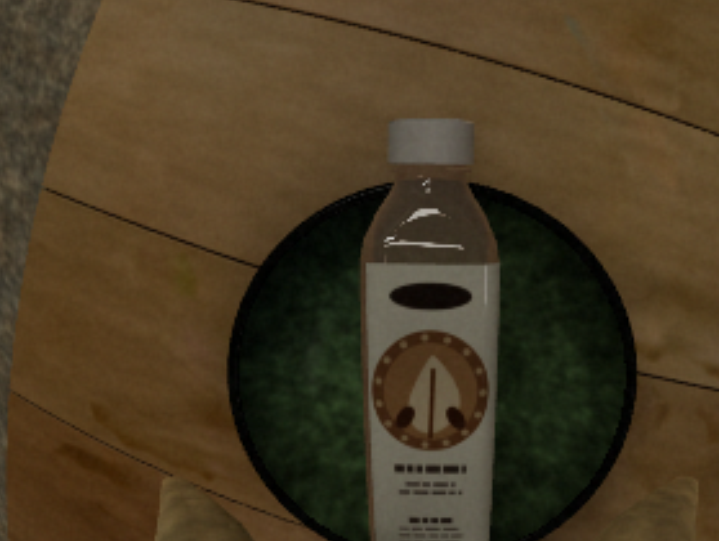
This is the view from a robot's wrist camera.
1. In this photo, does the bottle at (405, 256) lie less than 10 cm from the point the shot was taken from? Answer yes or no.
no
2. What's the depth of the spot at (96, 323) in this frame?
The depth is 33.7 cm.
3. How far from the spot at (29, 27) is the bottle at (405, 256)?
About 98.0 cm apart.
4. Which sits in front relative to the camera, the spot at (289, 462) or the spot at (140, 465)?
the spot at (289, 462)
